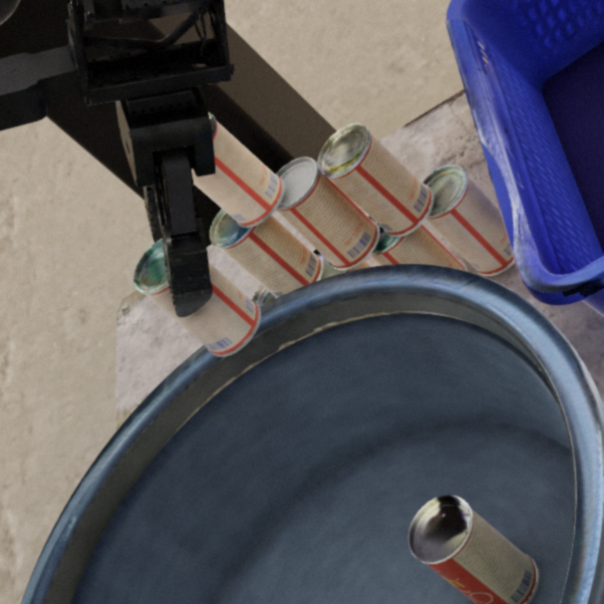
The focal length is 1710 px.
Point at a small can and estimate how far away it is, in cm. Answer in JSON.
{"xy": [459, 537], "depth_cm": 114.6}
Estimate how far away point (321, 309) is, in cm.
129.7
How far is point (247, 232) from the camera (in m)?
1.365
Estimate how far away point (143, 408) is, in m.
1.361
